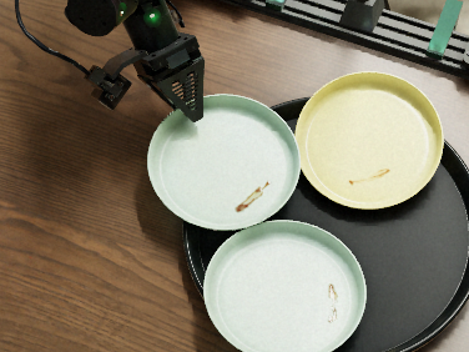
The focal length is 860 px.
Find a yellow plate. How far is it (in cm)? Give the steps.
Location: (353, 120)
Edge pixels: (356, 72), (383, 208)
Apparent size = √((383 - 356)² + (208 - 72)²) = 139 px
Physical size ≈ 18.2 cm
Distance = focal length · physical size / apparent size = 860 · 18.2 / 139 = 112.6 cm
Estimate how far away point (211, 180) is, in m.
1.047
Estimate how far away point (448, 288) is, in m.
1.009
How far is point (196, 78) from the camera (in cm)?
103.1
